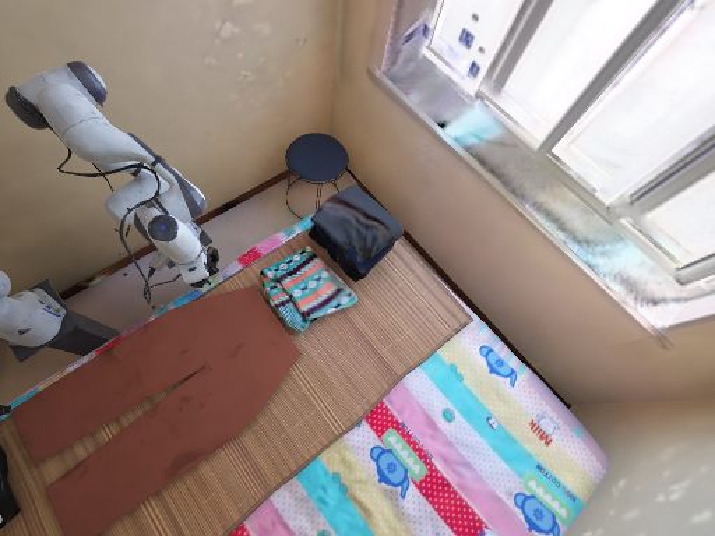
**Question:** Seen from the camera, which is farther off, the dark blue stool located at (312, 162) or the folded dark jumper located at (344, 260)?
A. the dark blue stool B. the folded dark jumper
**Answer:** A.

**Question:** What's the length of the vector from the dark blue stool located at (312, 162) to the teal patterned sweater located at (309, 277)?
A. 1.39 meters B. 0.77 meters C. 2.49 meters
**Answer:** B.

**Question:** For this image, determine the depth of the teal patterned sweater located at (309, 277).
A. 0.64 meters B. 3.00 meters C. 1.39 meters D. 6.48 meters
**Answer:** C.

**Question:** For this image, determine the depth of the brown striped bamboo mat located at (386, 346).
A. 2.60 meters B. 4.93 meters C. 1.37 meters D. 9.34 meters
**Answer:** C.

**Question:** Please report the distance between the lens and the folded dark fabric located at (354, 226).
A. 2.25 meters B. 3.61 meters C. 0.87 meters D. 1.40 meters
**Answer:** D.

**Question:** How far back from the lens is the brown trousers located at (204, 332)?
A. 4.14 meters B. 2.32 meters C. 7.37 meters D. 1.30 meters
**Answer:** D.

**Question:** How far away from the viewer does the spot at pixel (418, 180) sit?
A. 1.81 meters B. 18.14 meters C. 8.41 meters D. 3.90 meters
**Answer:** A.

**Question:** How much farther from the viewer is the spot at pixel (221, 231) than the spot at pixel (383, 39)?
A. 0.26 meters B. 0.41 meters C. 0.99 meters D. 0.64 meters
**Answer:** D.

